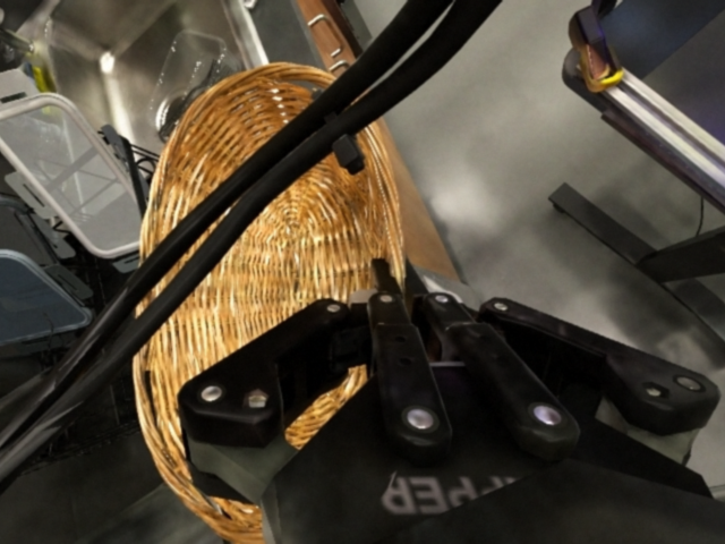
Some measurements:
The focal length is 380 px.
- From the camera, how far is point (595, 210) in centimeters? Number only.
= 103.4
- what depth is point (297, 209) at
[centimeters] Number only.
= 22.5
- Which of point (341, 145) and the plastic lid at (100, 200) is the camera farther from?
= plastic lid at (100, 200)
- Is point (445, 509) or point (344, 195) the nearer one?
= point (445, 509)
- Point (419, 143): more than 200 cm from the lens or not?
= No.
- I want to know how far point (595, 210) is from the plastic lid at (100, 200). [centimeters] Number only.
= 109.9
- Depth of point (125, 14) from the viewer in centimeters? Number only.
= 73.6
